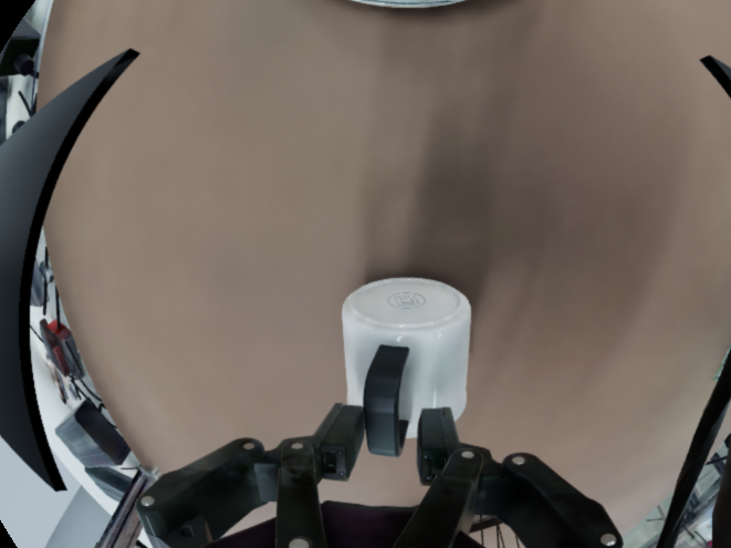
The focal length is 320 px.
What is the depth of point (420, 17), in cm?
16.7
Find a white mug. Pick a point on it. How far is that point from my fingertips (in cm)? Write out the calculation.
Where the fingertips would meet: pixel (392, 421), depth ≈ 16.7 cm
White mug: pixel (397, 319), depth ≈ 18.6 cm
Ahead = object depth - fingertip depth = 18.6 - 16.7 = 1.9 cm
Right of the fingertips ≈ 0.3 cm
Down from the fingertips ≈ -5.5 cm
Distance = √(ahead² + right² + down²) = √(1.9² + 0.3² + (-5.5)²) = 5.8 cm
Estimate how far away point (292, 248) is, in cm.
24.0
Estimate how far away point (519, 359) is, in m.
0.282
